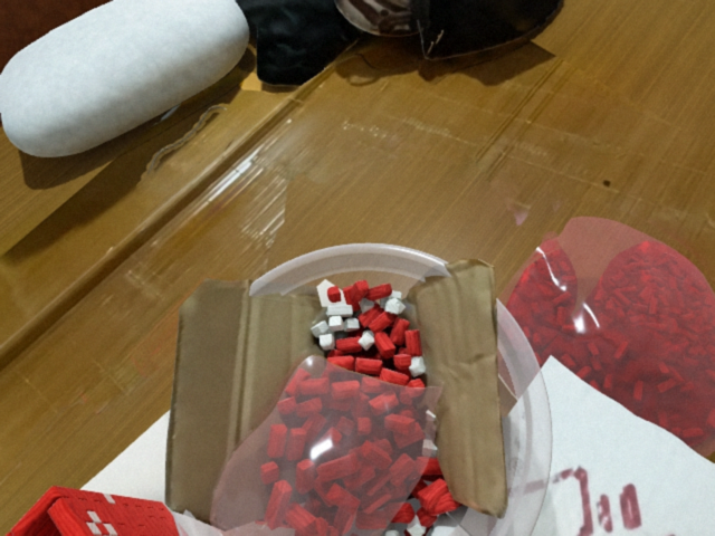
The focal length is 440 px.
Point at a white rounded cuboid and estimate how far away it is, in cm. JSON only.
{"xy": [101, 66], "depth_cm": 93.6}
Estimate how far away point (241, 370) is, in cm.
23.9
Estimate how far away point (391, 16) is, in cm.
94.5
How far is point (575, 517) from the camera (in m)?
0.22
